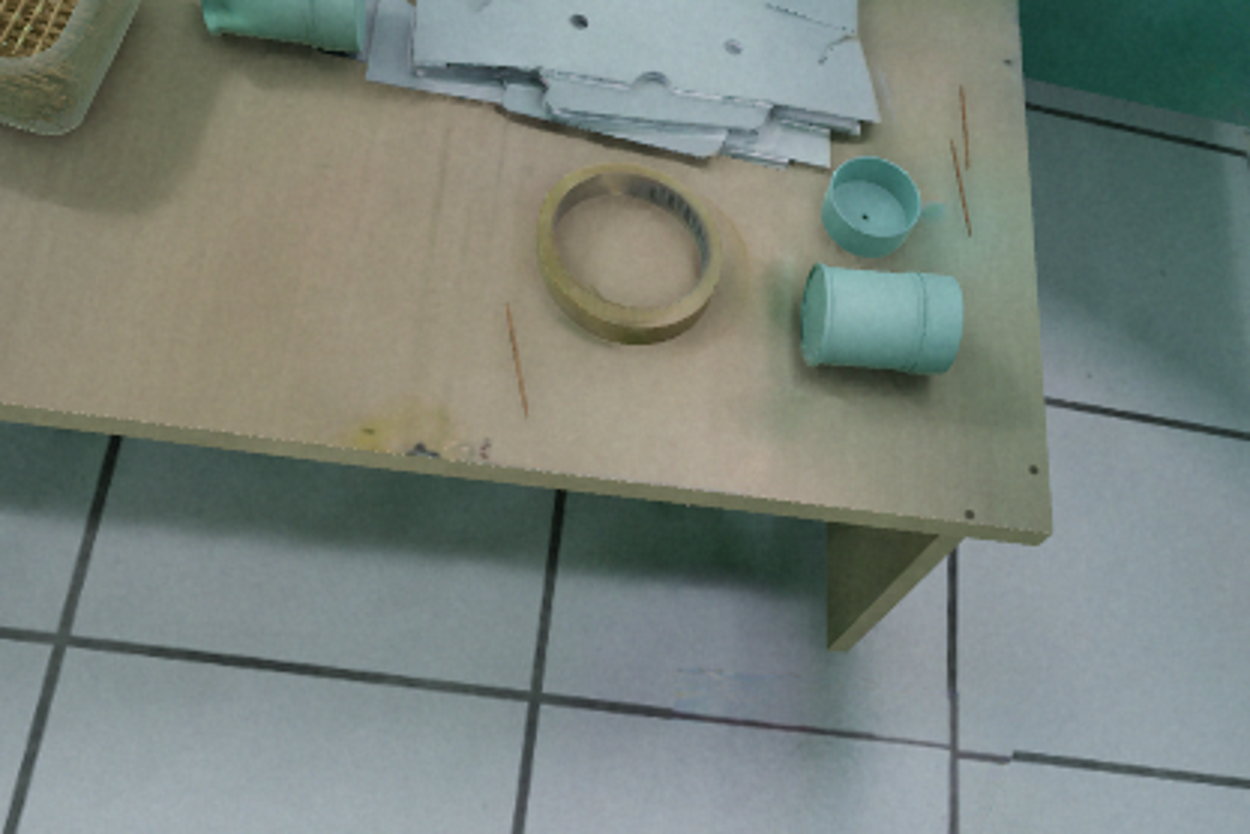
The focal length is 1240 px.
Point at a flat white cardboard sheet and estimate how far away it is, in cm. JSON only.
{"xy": [645, 103], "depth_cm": 62.6}
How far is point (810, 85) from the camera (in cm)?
65.2
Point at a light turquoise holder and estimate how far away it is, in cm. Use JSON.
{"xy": [843, 334], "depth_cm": 57.9}
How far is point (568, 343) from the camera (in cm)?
58.9
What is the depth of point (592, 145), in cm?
62.9
